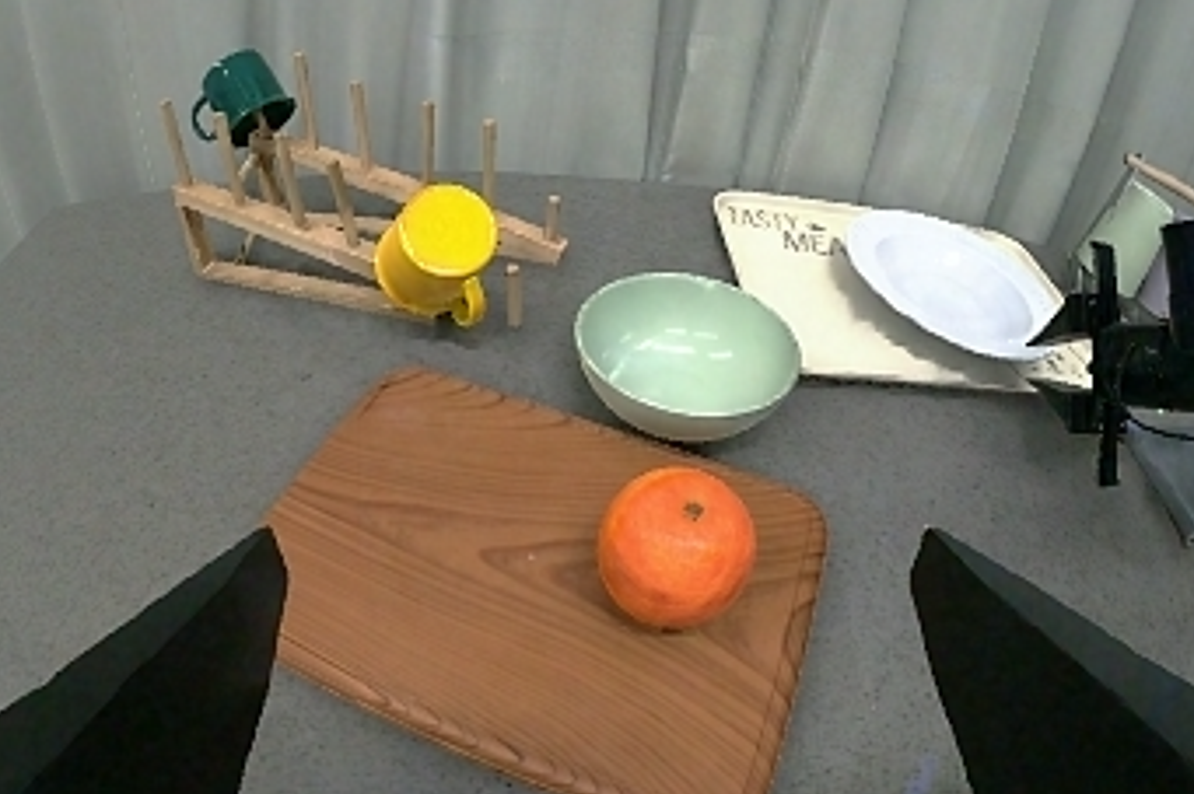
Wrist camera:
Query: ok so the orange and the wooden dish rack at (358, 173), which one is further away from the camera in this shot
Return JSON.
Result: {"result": "wooden dish rack"}
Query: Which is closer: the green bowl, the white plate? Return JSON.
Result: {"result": "green bowl"}
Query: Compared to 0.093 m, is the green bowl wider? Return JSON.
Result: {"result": true}
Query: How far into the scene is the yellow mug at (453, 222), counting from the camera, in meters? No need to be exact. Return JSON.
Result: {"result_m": 0.40}
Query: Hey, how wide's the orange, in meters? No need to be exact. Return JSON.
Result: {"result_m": 0.07}
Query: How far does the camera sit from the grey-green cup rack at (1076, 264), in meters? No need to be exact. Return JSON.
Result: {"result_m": 0.61}
